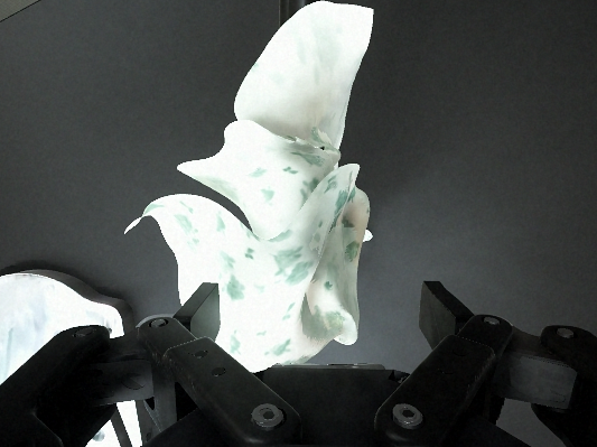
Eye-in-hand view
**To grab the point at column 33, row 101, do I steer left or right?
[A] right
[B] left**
B

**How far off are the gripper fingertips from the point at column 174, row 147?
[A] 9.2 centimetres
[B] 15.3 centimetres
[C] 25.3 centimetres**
C

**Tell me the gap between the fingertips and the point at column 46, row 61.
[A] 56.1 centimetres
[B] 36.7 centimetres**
B

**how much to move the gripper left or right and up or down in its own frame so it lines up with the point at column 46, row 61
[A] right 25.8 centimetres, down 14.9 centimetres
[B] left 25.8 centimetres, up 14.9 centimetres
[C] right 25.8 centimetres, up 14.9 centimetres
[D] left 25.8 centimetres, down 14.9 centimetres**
B

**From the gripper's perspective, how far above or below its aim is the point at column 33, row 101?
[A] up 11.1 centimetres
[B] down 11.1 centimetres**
A

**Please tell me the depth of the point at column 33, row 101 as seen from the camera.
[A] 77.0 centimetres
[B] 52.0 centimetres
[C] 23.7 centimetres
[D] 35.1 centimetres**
D

